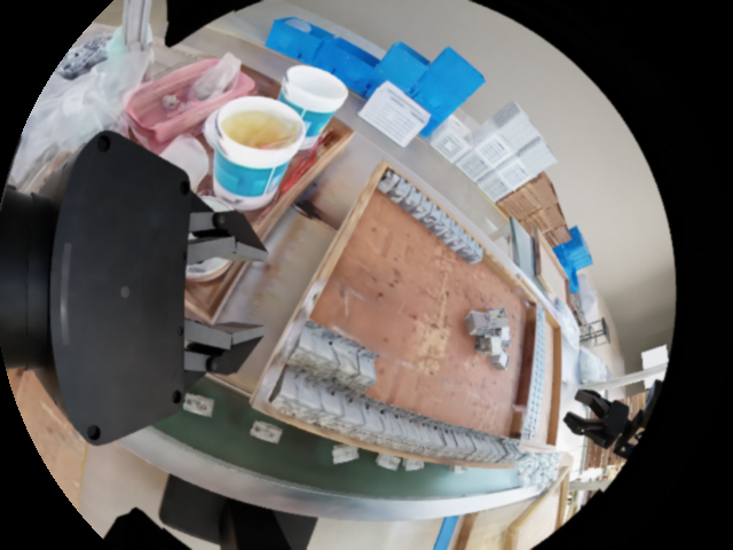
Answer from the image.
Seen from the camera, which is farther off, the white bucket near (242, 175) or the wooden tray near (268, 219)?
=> the wooden tray
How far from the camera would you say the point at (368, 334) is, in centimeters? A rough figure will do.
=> around 32 centimeters
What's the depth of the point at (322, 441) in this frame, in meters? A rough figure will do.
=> around 0.34 meters
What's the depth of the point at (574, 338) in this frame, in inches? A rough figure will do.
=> around 36 inches
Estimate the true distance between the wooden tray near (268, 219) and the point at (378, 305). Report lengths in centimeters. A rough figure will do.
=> around 20 centimeters
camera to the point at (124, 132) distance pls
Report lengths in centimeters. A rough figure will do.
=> around 25 centimeters
